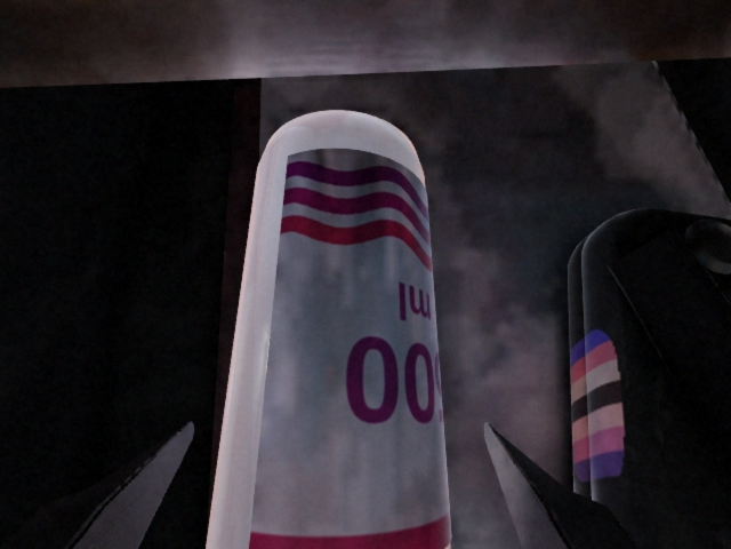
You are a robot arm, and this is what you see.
What's the z-distance of the clear plastic bottle seen at (x=313, y=476) from the camera? Answer: 75 millimetres
Camera distance of the point at (x=18, y=169)? Answer: 115 millimetres
I'm trying to tell which is farther from the camera, the point at (x=284, y=548) or the point at (x=540, y=445). Answer: the point at (x=540, y=445)
I want to know how far the point at (x=643, y=475) is from the camera. Answer: 99 millimetres
What's the distance to the point at (x=338, y=82) from the camera position? Answer: 199 millimetres
how far is the point at (x=97, y=134) from the clear plastic bottle seen at (x=313, y=476) in real life Answer: 165 millimetres
